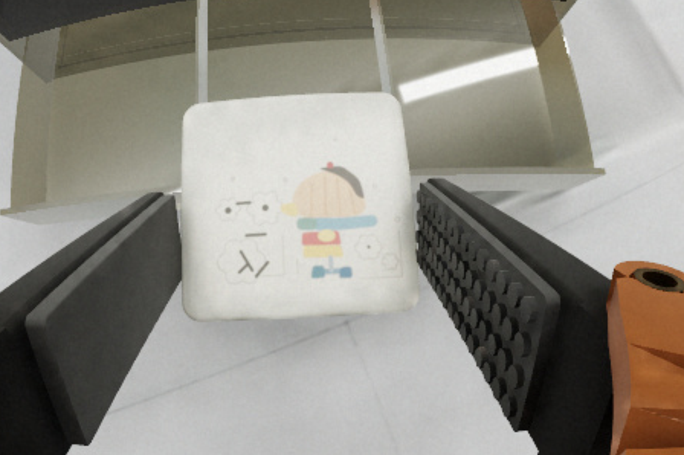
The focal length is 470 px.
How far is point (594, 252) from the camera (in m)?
0.169
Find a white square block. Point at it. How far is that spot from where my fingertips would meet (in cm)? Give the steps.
Where the fingertips would meet: at (296, 222), depth ≈ 11.4 cm
White square block: at (281, 246), depth ≈ 10.9 cm
Forward = object depth − fingertip depth = 10.9 − 11.4 = -0.5 cm
Right of the fingertips ≈ -0.4 cm
Down from the fingertips ≈ 0.6 cm
Straight-line distance = √(forward² + right² + down²) = √((-0.5)² + (-0.4)² + 0.6²) = 0.9 cm
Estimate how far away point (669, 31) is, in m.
0.176
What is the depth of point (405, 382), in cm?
16.8
